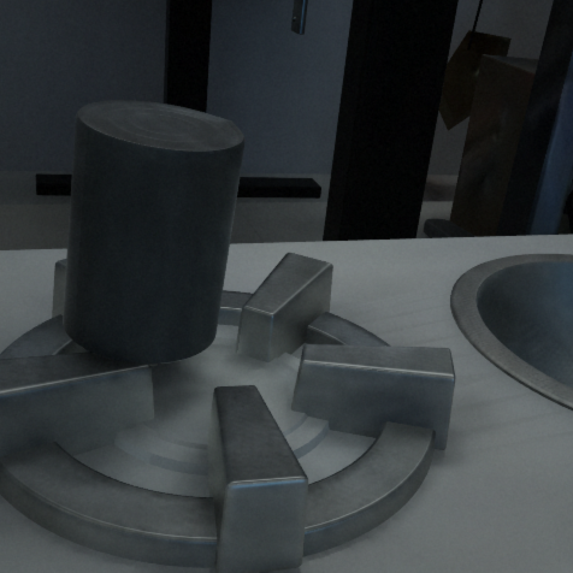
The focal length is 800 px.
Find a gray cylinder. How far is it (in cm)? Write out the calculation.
Location: (157, 244)
Opposite edges: (134, 363), (163, 103)
Size in the image = √((163 − 134)² + (363 − 103)²) = 262 px
Actual size ≈ 7.2 cm
Distance from the camera = focal length × actual size ÷ size in the image = 800 × 7.2 ÷ 262 = 22.0 cm
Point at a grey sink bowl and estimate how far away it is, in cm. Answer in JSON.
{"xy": [563, 355], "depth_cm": 39.9}
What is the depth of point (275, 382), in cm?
25.1
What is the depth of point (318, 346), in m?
0.241
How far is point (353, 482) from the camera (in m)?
0.209
